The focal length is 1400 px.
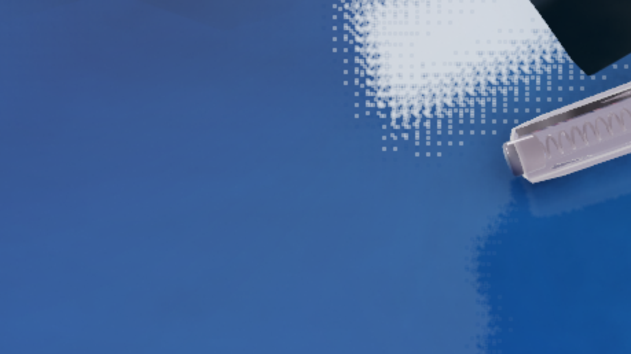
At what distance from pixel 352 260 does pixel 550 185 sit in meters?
0.04

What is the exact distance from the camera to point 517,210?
27.1 cm

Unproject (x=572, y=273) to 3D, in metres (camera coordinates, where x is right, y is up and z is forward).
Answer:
(0.048, -0.018, 0.259)

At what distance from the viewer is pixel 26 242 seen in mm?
295

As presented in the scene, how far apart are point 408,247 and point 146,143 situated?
0.224 ft

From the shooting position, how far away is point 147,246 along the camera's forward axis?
0.942ft

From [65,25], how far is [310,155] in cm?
8.1

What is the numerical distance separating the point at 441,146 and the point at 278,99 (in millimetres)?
41

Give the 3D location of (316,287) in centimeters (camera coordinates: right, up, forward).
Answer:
(0.0, -2.1, 27.1)

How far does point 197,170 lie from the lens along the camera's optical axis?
0.976 feet

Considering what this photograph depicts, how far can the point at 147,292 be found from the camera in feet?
0.92

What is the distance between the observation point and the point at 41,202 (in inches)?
11.88

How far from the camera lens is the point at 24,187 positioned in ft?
1.00

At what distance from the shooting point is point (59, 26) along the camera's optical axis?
338mm

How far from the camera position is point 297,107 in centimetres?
30.3

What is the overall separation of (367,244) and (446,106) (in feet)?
0.12

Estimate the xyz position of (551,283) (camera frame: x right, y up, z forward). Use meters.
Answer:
(0.044, -0.020, 0.259)
